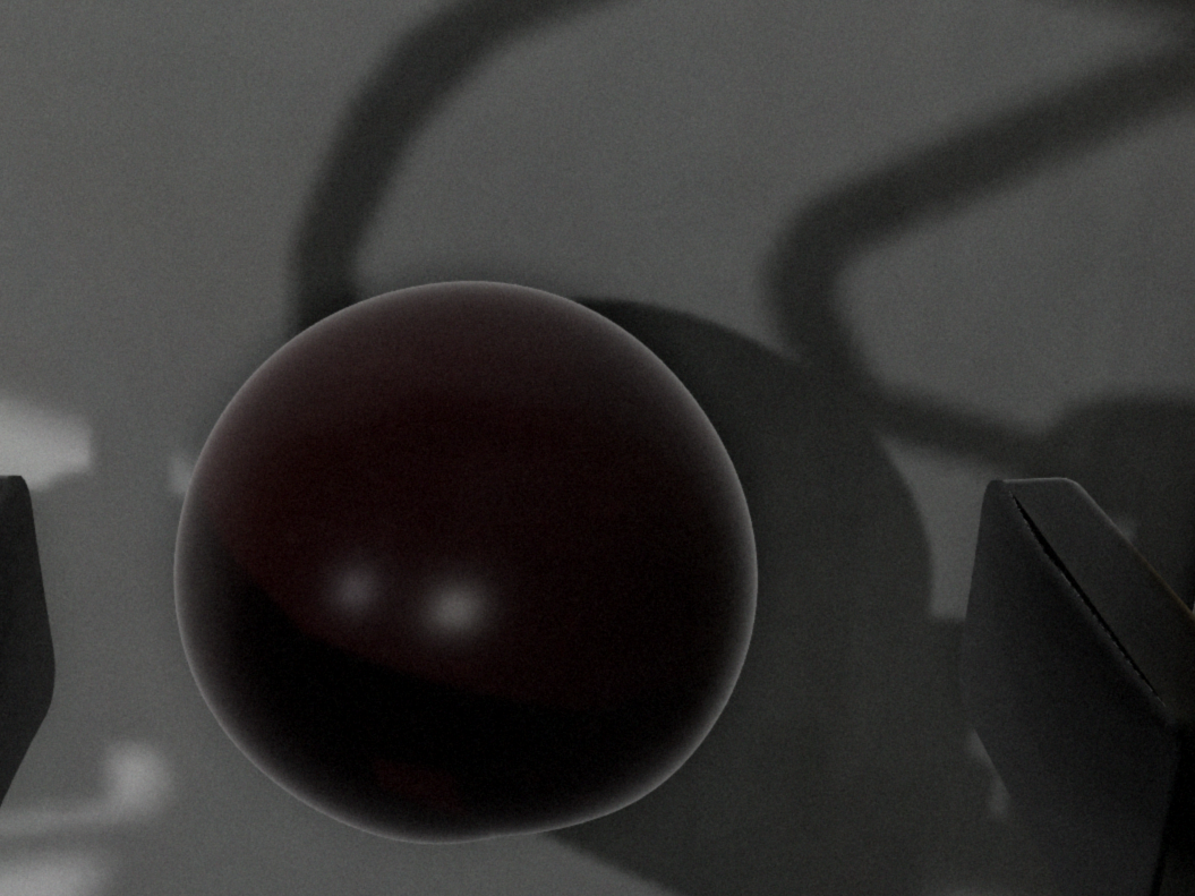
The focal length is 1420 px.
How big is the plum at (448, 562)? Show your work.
Physical size ~ 5.1 cm
Edge pixels: (174, 600), (750, 522)
Size in the image = sqrt((750 - 174)**2 + (600 - 522)**2) = 581 px
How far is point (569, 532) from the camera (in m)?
0.114
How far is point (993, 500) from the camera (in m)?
0.113
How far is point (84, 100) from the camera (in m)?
0.146
